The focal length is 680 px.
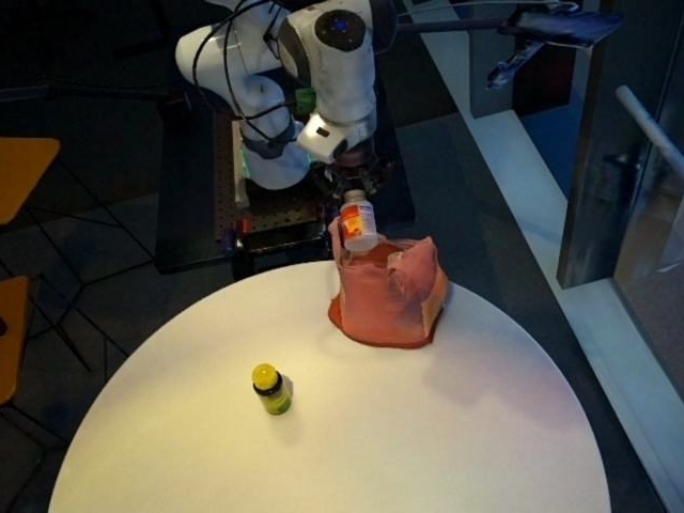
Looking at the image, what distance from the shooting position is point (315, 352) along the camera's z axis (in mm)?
1247

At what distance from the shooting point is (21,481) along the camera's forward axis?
234.5cm

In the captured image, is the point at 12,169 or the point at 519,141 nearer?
the point at 12,169

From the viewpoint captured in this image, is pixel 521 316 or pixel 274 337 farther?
pixel 521 316

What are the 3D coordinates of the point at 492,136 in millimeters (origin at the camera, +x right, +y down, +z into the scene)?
(662, -530, 2982)

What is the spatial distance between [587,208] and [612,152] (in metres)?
0.233

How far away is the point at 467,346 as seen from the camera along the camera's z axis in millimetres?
1207

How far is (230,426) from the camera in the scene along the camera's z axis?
1183 mm

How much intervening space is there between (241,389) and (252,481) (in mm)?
172

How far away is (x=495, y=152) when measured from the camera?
9.582 ft

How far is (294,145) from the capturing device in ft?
4.980

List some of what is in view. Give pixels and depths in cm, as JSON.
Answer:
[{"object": "red plastic bag", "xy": [369, 301], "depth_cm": 117.6}, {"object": "yellow bottle", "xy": [276, 398], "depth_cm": 113.3}, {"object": "small white pill bottle", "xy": [362, 214], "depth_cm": 112.9}]

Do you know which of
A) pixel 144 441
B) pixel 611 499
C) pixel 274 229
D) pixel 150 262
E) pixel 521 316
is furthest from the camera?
pixel 150 262

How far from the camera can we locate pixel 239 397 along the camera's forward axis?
3.986 feet

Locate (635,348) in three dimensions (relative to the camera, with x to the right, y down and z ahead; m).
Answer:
(0.989, 0.312, 2.270)

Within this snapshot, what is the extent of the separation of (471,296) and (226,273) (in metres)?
1.654

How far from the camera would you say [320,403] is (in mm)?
1184

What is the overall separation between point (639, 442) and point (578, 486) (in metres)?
1.205
